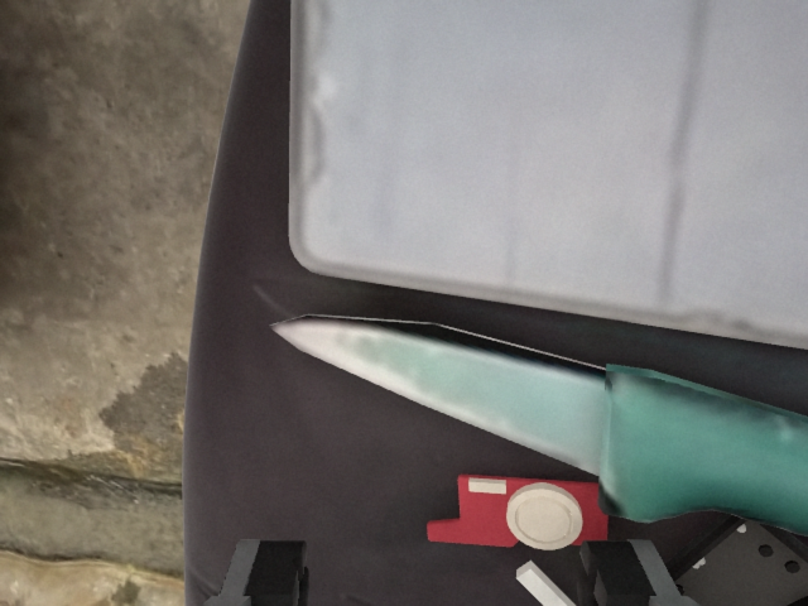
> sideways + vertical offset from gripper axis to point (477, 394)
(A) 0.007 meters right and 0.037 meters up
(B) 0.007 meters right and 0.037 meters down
(A) 0.007 meters right and 0.037 meters up
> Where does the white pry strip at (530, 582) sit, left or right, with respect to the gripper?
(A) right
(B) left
(A) right
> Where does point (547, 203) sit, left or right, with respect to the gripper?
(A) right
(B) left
(A) right
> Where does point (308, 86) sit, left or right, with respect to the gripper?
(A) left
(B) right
(A) left
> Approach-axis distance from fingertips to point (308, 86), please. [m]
0.016 meters
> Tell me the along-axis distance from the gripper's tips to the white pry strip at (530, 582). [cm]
0.9 centimeters
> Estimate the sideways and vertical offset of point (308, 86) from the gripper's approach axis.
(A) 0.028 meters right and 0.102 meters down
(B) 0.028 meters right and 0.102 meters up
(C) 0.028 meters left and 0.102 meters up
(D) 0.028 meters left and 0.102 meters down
(C) 0.028 meters left and 0.102 meters up
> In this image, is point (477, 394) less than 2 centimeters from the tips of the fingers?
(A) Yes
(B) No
(B) No
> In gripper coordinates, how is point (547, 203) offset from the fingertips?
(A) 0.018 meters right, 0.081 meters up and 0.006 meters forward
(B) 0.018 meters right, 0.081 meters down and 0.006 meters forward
(A) 0.018 meters right, 0.081 meters up and 0.006 meters forward
